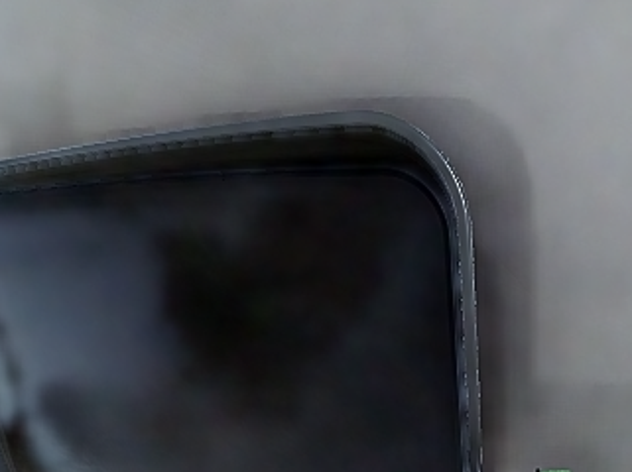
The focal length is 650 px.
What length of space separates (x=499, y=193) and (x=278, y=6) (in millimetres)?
86

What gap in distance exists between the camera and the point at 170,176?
0.22 m

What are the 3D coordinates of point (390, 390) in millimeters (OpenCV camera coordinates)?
(22, 47, 193)

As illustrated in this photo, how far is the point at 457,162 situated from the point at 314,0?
0.06m

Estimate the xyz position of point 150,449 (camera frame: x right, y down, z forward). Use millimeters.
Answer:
(-79, 95, 285)

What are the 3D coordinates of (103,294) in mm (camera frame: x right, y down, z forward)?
(-92, 22, 271)

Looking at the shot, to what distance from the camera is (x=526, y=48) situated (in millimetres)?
148

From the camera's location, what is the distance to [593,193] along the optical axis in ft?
0.48

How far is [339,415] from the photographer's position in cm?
20.9

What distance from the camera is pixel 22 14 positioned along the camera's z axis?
0.882 ft

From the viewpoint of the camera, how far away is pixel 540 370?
0.17 meters

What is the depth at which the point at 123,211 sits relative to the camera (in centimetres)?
24.8

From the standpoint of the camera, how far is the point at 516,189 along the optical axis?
0.16 metres

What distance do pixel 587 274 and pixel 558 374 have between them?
1.20 inches

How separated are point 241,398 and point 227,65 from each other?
118mm

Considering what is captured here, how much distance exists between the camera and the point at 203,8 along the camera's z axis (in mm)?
205
